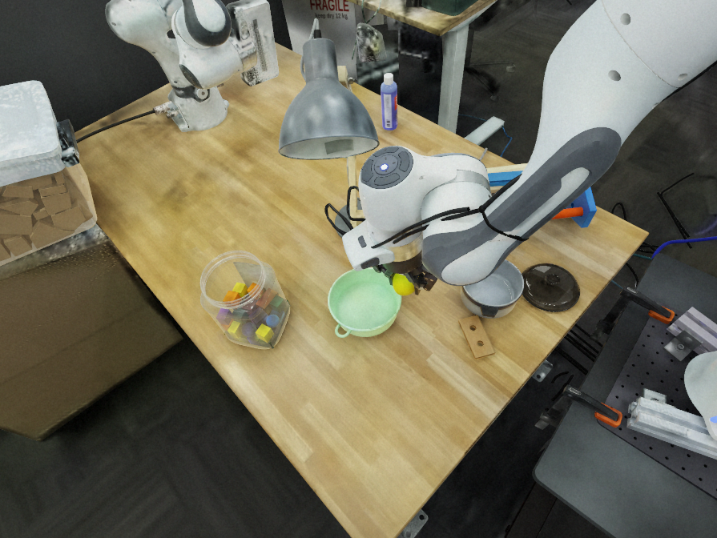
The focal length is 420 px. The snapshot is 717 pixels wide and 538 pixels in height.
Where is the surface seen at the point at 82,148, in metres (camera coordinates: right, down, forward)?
(-0.888, -0.387, 1.359)

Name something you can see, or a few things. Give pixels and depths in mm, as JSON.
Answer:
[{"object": "lamp", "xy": [321, 110], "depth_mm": 578}, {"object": "wooden block", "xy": [469, 334], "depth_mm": 860}, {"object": "purple bottle", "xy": [387, 116], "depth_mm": 1229}, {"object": "black pot lid", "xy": [540, 287], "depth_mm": 895}]

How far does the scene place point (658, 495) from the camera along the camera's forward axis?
674 mm

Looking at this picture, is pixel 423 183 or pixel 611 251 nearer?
pixel 423 183

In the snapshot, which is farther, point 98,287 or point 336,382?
point 98,287

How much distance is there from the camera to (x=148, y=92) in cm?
208.4

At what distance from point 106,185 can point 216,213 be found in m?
0.389

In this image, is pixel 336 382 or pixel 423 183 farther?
pixel 336 382

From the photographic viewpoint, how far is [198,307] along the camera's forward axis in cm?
97.1

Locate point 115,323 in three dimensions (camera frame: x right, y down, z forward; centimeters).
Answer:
(-71.4, 16.2, 124.1)

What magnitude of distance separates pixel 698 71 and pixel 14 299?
1341 mm

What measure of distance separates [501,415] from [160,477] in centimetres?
122.7

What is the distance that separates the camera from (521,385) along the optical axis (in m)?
0.801

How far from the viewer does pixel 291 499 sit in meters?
1.407

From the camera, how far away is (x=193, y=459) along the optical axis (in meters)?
1.511

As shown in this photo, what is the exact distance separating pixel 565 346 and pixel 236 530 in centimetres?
134.3

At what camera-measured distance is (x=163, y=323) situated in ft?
4.344

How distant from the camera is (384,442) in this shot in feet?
2.510
